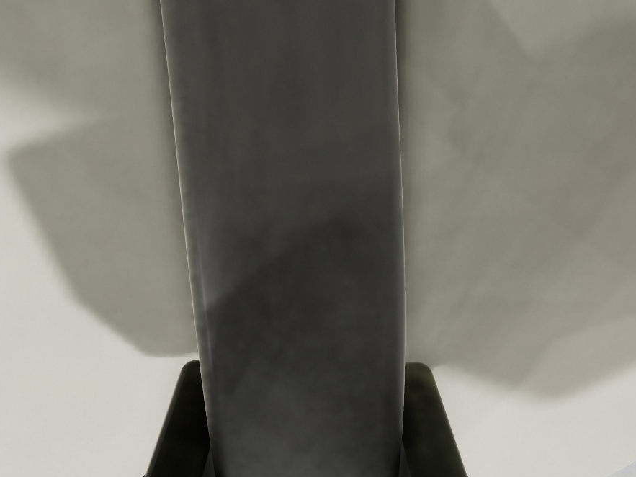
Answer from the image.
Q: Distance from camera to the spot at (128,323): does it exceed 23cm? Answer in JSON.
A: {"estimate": false}
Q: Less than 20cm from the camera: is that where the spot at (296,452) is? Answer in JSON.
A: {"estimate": true}
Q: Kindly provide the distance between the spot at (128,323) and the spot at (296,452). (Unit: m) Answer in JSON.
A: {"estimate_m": 0.037}
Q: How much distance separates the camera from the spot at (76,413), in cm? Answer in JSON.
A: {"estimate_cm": 10.9}
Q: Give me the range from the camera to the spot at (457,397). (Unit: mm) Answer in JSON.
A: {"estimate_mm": 121}
